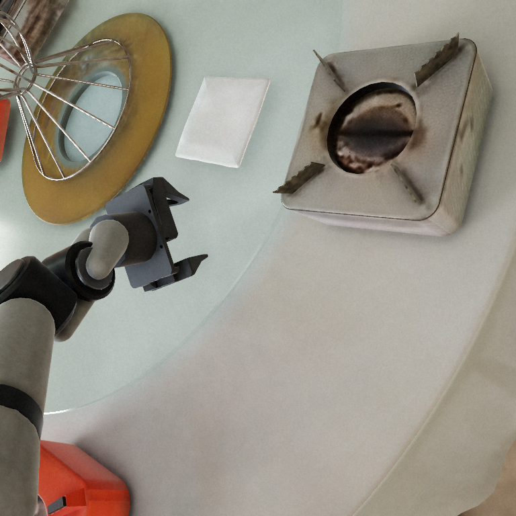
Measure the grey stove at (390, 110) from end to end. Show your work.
Physical size ≈ 17.9 cm
Edge pixels: (362, 228), (406, 45)
Apparent size = sqrt((406 - 362)^2 + (228 - 45)^2) = 188 px
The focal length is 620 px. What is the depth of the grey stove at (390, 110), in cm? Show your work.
Depth = focal length * physical size / apparent size = 620 * 17.9 / 188 = 59.0 cm
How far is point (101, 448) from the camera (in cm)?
80.8
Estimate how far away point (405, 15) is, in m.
0.701
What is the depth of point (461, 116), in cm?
54.3
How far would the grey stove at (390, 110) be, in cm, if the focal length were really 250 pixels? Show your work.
Depth = focal length * physical size / apparent size = 250 * 17.9 / 188 = 23.8 cm
